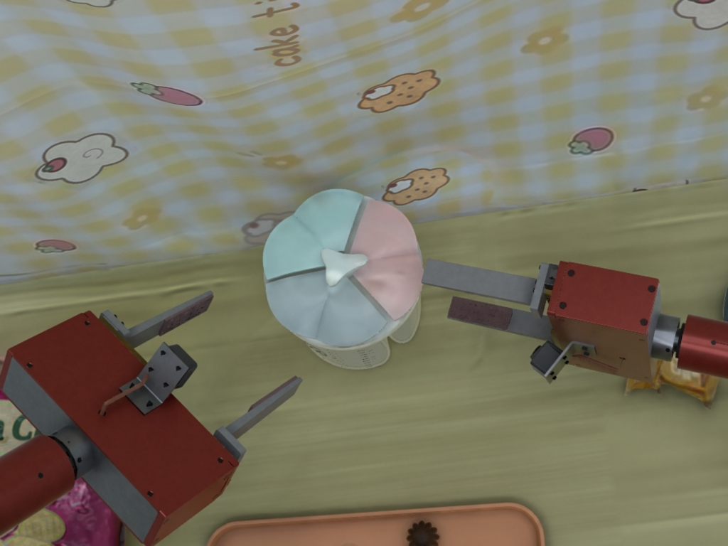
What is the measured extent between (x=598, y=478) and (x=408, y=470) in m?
0.175

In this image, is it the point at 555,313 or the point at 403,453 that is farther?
the point at 403,453

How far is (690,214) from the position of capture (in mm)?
1040

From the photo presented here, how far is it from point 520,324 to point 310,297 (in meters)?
0.185

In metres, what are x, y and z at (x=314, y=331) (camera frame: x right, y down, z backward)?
(-0.041, 0.049, -0.893)

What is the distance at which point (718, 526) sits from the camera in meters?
0.959

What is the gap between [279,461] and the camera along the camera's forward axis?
1012 mm

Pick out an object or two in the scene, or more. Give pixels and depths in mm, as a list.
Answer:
- round dark chocolate [419,538]: 958 mm
- clear compartment jar [338,267]: 894 mm

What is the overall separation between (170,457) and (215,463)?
0.031m

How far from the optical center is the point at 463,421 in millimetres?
1006

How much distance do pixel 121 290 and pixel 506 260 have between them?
0.384 meters

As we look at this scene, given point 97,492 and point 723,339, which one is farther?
point 723,339

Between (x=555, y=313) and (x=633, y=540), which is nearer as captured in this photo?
(x=555, y=313)

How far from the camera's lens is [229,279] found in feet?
3.496

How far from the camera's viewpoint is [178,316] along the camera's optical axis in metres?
0.838

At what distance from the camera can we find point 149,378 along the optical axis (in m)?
0.757

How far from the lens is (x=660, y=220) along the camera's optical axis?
104.1 cm

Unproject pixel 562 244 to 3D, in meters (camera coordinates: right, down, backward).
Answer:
(0.194, -0.028, -1.044)
